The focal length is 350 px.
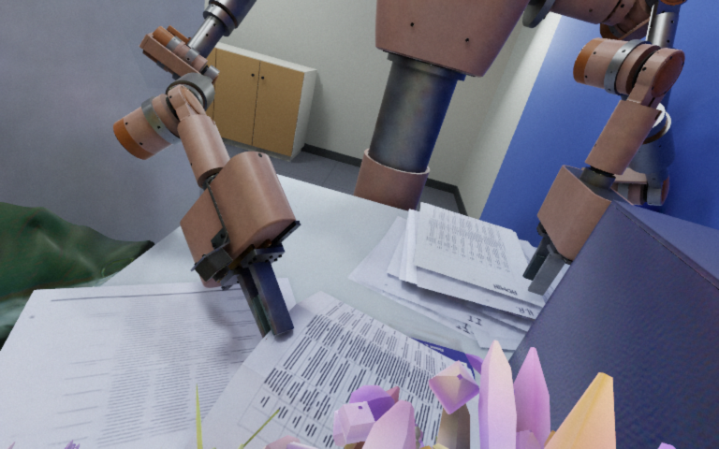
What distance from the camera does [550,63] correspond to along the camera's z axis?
1576 millimetres

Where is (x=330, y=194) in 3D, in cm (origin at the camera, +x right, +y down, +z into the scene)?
(-6.9, -7.1, 80.7)

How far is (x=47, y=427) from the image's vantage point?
0.891ft

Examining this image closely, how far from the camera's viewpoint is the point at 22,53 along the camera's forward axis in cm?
59.2

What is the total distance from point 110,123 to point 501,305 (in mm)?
890

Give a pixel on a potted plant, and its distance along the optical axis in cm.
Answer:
(514, 418), 4.9 cm

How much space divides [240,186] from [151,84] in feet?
2.33

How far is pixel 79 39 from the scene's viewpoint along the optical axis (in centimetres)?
66.6

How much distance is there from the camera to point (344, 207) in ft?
2.51

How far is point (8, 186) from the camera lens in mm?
641

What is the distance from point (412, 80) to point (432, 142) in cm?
15.5

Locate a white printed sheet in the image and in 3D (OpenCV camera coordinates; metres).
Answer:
(471, 254), at (0.204, 0.055, 0.633)

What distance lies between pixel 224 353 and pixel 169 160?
0.80 metres

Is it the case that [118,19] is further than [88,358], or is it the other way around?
[118,19]

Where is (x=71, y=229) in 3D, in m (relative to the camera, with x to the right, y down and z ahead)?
(-0.397, 0.007, 0.479)

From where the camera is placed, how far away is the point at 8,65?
582 mm

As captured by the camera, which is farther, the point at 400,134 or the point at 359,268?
the point at 400,134

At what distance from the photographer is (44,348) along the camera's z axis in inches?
12.81
